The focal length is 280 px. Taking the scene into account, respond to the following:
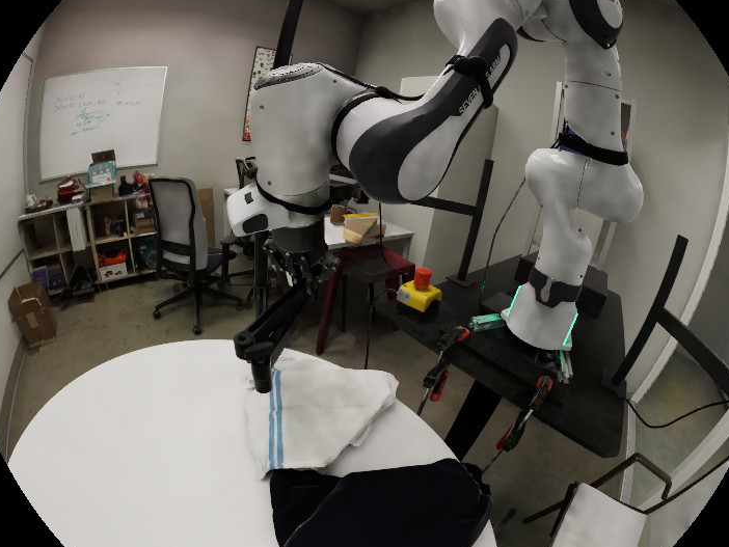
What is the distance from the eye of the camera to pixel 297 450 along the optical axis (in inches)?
15.17

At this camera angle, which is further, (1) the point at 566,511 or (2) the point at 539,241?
(2) the point at 539,241

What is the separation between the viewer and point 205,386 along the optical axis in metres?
0.493

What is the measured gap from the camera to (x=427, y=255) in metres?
1.842

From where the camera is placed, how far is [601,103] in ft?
0.913

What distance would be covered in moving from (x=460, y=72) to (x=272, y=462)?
55.0 centimetres

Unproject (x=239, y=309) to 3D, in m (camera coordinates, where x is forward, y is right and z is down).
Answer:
(1.943, -0.927, 0.269)

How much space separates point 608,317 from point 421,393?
1.049 metres

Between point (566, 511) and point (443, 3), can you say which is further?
point (566, 511)

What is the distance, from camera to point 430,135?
22.1cm

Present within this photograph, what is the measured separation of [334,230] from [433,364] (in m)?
1.039

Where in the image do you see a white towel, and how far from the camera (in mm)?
(295, 410), 458 mm

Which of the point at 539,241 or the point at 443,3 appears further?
the point at 539,241

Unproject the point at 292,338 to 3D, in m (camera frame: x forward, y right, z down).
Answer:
(1.759, -0.468, 0.424)

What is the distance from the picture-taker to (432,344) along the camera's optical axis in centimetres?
54.4

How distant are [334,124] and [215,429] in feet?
1.704

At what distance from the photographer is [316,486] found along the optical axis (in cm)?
34.1

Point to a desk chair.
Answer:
[172,221]

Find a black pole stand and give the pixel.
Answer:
[288, 20]

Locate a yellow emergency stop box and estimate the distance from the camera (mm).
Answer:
[428, 304], 597 mm

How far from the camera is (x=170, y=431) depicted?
0.372 metres
